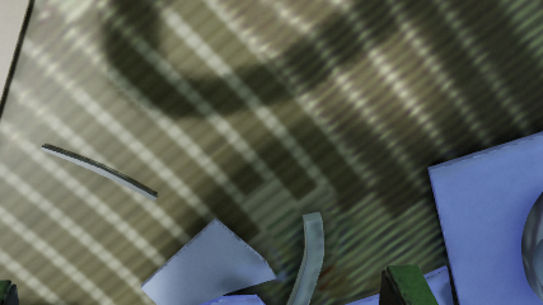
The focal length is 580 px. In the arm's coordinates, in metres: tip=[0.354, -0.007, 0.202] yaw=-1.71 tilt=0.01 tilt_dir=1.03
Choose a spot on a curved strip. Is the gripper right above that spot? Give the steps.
Curved strip: at (313, 225)
Spot straight below the gripper: (199, 92)
Offset right in the image ≈ 0.057 m
Offset up in the image ≈ -0.073 m
Image right, in the arm's axes = (cos(yaw), sin(yaw)) = (cos(-1.71), sin(-1.71)) = (-0.139, -0.990)
Image up, in the arm's axes = (-sin(yaw), cos(yaw)) = (0.990, -0.139)
Move = offset right × image right + offset up × image up = 0.057 × (-0.139, -0.990) + (-0.073) × (0.990, -0.139) = (-0.080, -0.046) m
Goal = tip + move = (0.354, -0.007) + (-0.080, -0.046) = (0.274, -0.053) m
Distance to move = √((-0.080)² + (-0.046)²) = 0.092 m
Lined up (within 0.02 m)? 0.092 ≥ 0.02, so no
